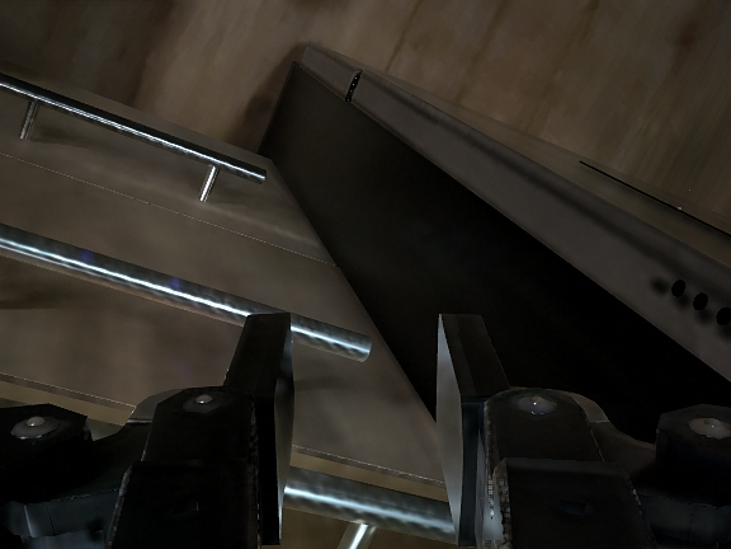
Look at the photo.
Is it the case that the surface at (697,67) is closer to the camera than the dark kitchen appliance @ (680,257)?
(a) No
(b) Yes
a
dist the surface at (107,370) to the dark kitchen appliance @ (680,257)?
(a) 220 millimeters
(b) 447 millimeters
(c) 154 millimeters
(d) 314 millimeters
a
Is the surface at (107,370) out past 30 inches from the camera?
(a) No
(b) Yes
a
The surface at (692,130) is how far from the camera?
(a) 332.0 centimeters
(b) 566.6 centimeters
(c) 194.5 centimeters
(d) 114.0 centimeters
d
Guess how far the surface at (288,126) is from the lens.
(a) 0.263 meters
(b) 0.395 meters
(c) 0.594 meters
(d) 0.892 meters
d
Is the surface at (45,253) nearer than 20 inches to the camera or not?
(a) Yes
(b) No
a
